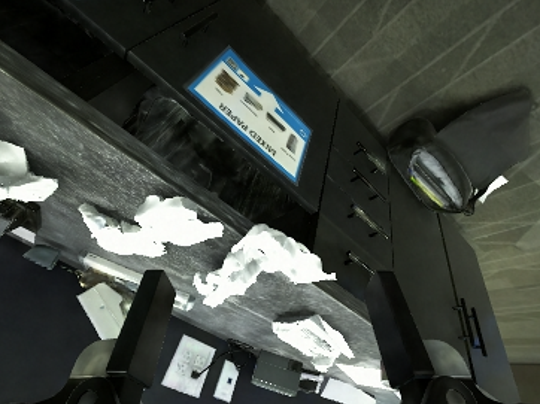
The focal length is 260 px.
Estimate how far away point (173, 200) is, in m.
0.342
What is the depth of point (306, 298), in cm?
50.9
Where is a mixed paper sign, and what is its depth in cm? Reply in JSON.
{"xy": [281, 115], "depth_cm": 62.9}
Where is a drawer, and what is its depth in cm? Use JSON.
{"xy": [339, 209], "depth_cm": 64.5}
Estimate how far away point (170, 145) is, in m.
0.772
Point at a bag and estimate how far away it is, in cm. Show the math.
Location: (457, 151)
Edges: (403, 178), (529, 142)
Apparent span = √((529 − 403)² + (178 − 142)²) = 131 px
Physical span ≈ 50.0 cm
Depth = focal length × physical span ÷ apparent span = 260 × 50.0 ÷ 131 = 99.2 cm
